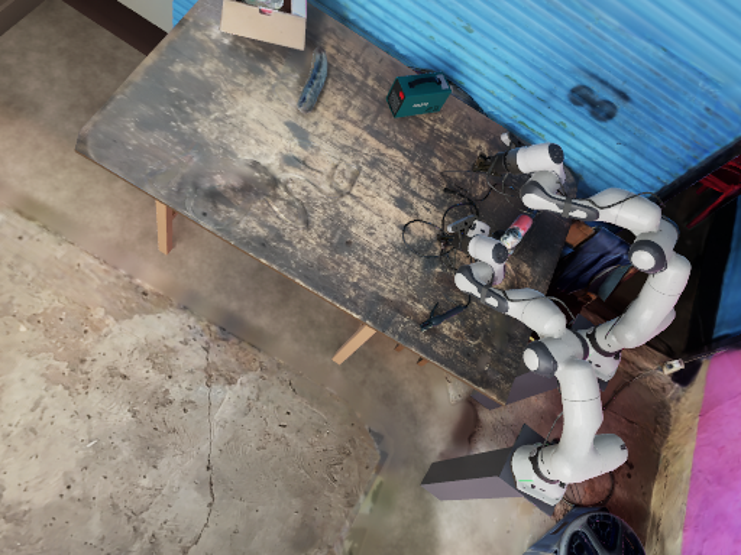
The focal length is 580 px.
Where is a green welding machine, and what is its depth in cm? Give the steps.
Pixel: (426, 100)
Edges: (386, 99), (451, 89)
Apparent size = sqrt((451 - 386)^2 + (99 - 89)^2) = 66 px
True size: about 27.6 cm
Distance = focal length * true size / apparent size = 580 * 27.6 / 66 = 242.5 cm
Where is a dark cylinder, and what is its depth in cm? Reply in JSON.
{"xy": [308, 100], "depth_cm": 232.2}
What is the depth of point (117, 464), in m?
2.514
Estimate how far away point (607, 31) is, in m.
2.173
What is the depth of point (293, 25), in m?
2.379
